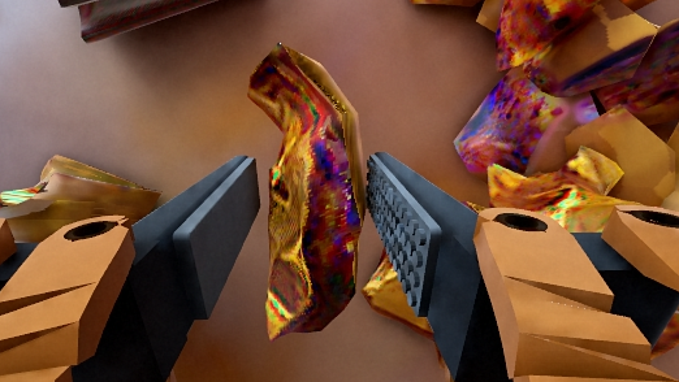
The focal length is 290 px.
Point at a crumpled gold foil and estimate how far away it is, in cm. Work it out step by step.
Location: (298, 186)
Edges: (299, 53), (323, 328)
Span in pixels = √((323 − 299)² + (328 − 53)²) = 276 px
Actual span ≈ 9.5 cm
Distance from the camera = focal length × actual span / span in pixels = 290 × 9.5 / 276 = 10.0 cm
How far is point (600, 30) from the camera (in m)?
0.15
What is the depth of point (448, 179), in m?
0.18
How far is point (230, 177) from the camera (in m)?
0.08
